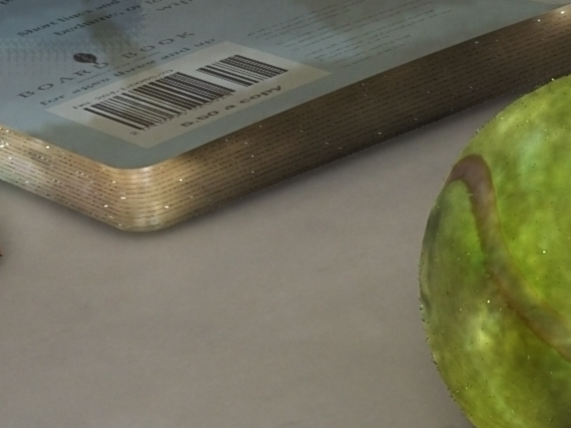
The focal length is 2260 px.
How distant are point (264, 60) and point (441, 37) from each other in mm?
39

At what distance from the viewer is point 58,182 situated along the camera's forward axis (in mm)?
461

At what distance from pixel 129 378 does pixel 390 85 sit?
0.381ft

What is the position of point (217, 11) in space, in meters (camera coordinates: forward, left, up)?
(0.523, 0.016, 0.047)

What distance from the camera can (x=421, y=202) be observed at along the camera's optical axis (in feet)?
1.472

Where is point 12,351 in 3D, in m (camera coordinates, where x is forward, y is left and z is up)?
(0.401, 0.048, -0.024)

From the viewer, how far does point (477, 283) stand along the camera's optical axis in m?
0.312

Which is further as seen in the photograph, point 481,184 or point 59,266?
point 59,266

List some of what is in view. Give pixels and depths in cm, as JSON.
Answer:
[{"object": "blue-grey rectangular slab", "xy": [151, 102], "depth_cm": 47.2}]

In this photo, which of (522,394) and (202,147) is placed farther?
(202,147)

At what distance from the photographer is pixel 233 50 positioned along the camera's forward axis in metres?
0.497

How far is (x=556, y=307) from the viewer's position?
30.4cm

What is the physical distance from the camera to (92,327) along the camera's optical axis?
40.8 cm

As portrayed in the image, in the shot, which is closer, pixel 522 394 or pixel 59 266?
pixel 522 394

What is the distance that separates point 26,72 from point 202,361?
12.9cm

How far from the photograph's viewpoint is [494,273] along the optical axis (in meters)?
0.310

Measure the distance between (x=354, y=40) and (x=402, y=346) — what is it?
4.80 inches

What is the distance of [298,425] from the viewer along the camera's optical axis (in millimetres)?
366
